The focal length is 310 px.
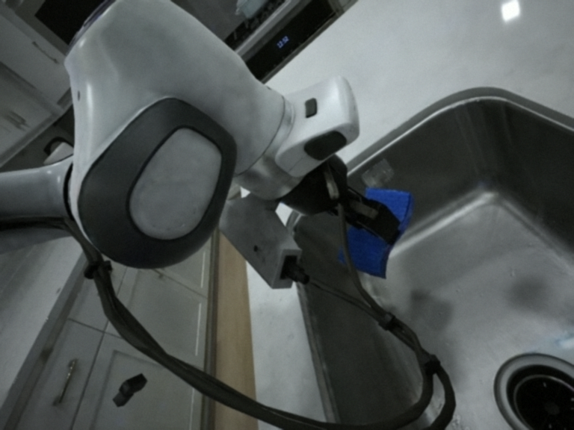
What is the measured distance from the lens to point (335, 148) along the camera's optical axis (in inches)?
9.60

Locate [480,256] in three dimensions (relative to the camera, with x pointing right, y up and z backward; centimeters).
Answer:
(35.8, -7.7, -56.6)

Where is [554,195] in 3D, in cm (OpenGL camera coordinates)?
(41.9, 3.0, -48.1)

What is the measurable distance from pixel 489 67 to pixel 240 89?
1.550ft

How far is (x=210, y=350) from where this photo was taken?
75.68 inches

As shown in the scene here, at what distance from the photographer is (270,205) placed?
0.949 ft

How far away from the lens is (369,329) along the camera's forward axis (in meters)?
0.586

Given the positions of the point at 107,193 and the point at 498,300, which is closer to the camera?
the point at 107,193

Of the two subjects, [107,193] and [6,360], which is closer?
[107,193]

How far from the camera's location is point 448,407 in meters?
0.150

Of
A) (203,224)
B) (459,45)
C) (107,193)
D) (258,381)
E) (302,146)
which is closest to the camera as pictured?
(107,193)

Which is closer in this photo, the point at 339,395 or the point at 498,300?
the point at 339,395

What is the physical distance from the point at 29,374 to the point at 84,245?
4.160 ft

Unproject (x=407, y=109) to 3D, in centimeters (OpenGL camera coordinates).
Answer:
(22.0, 19.3, -55.8)

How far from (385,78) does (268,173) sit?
1.794 feet

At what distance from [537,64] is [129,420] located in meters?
1.681

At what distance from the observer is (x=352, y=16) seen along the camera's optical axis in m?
1.043

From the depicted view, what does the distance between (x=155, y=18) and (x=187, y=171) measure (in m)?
0.092

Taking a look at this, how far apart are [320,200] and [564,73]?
38.2 cm

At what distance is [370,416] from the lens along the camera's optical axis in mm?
401

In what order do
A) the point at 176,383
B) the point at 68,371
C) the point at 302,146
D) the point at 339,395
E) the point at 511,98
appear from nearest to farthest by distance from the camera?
the point at 302,146 < the point at 339,395 < the point at 511,98 < the point at 68,371 < the point at 176,383

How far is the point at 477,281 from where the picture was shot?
546 millimetres

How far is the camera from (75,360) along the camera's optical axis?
1.224 m
